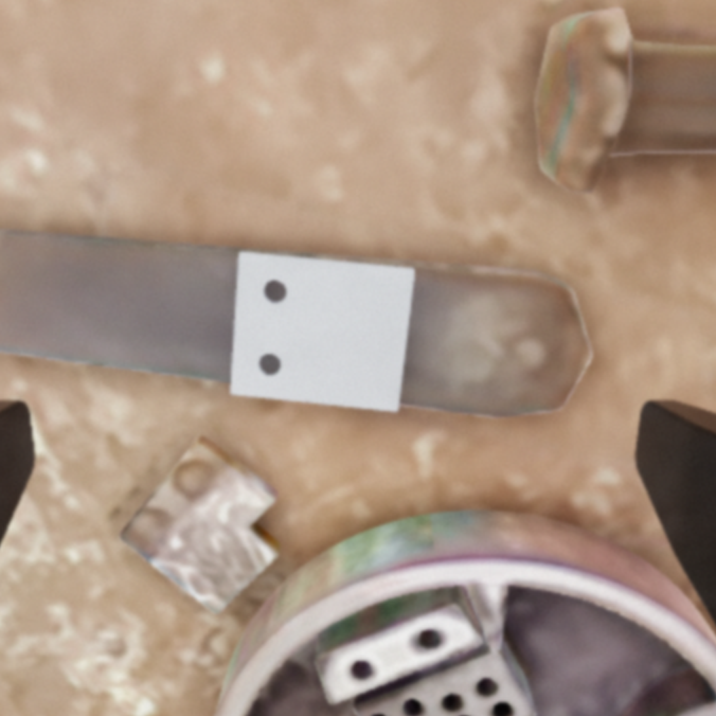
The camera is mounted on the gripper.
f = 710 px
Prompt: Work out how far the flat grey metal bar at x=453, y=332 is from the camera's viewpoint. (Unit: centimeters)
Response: Seen from the camera, the flat grey metal bar at x=453, y=332 lies at a depth of 17.6 cm.

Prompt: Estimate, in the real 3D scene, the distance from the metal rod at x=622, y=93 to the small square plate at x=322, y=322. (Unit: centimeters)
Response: The metal rod at x=622, y=93 and the small square plate at x=322, y=322 sit about 8.3 cm from each other.

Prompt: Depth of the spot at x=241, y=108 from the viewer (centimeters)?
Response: The depth of the spot at x=241, y=108 is 16.5 cm.

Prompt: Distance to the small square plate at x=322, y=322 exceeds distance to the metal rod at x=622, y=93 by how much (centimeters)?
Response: The range offset of the small square plate at x=322, y=322 beyond the metal rod at x=622, y=93 is 4.6 cm.

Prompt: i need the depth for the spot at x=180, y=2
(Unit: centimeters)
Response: Measured from the camera, the spot at x=180, y=2 is 15.8 cm away.

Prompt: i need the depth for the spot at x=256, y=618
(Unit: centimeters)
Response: From the viewpoint of this photo, the spot at x=256, y=618 is 20.3 cm away.

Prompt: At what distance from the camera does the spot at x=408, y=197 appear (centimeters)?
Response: In camera coordinates, the spot at x=408, y=197 has a depth of 17.1 cm.

